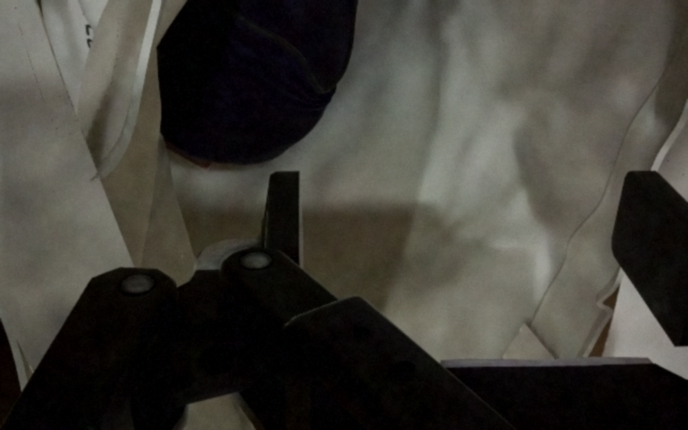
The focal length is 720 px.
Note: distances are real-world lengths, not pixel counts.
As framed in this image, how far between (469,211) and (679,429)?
218 millimetres

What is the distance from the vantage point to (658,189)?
15.0 cm

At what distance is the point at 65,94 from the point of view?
0.505 ft

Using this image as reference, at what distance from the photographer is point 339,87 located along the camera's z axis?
0.39 metres

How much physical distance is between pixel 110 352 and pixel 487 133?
0.24m

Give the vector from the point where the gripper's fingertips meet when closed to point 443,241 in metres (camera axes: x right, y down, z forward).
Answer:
(0.016, 0.016, 0.133)

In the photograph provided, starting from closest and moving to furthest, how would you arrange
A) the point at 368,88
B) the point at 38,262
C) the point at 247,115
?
the point at 38,262 < the point at 247,115 < the point at 368,88

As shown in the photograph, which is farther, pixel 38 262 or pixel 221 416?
pixel 221 416

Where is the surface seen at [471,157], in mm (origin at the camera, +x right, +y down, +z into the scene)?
(56, -25, 314)

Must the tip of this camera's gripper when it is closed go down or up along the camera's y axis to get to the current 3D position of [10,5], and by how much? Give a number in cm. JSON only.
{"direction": "up", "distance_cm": 4.5}

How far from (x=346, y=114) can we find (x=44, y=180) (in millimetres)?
245

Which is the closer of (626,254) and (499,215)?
(626,254)

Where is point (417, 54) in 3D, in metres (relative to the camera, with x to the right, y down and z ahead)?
(0.037, -0.080, 0.357)

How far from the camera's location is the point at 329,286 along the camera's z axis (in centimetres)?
34.5

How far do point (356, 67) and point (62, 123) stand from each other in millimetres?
250

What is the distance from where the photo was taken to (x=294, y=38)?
12.42 inches

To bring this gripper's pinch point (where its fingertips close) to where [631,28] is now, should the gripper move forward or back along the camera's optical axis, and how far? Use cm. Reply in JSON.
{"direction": "forward", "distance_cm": 5.3}

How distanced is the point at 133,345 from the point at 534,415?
54 mm

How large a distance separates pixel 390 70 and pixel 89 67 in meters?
0.20

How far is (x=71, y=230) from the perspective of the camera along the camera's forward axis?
0.15m

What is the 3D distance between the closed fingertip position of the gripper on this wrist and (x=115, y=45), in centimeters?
9.5

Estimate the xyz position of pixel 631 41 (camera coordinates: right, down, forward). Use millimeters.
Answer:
(89, -54, 222)

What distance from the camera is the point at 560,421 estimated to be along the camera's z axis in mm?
89

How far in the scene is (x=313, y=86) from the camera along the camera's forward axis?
1.076 feet

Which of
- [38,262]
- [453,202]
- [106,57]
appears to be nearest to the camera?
[38,262]

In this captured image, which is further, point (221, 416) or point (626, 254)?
point (221, 416)

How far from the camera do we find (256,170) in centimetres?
42.0
